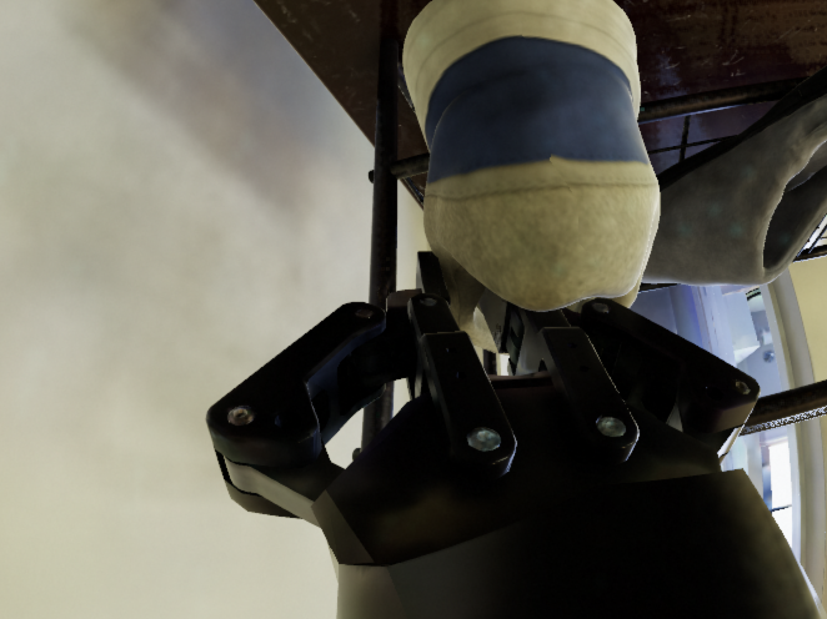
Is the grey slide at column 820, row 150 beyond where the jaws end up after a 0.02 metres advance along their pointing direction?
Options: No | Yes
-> Yes
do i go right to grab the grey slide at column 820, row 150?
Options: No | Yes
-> Yes
